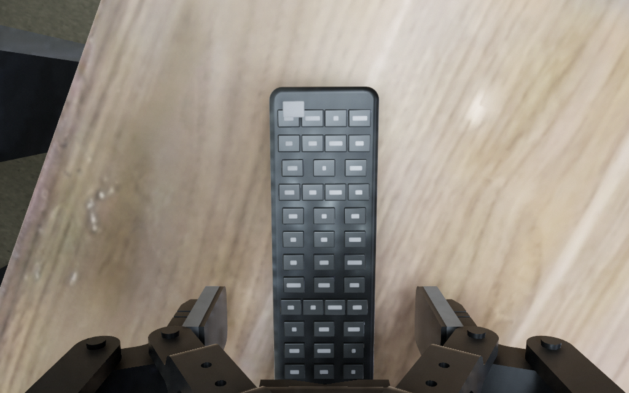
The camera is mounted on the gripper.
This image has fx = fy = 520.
Input: If I drew a straight line from the black tv remote at (308, 167) to the spot at pixel (400, 313), how long would it be?
Output: 80 millimeters
Input: Need depth of the black tv remote at (308, 167) from the camera.
Output: 197 millimeters
Input: Find the depth of the spot at pixel (10, 223).
Output: 1140 millimeters
Input: Between the spot at pixel (31, 149) and the spot at pixel (400, 313), what's closest to the camera?
Output: the spot at pixel (400, 313)
Input: Range to the spot at pixel (379, 59)?
Output: 207 millimeters
Input: Tell me the distance between the camera and the spot at pixel (173, 59).
Output: 207 millimeters
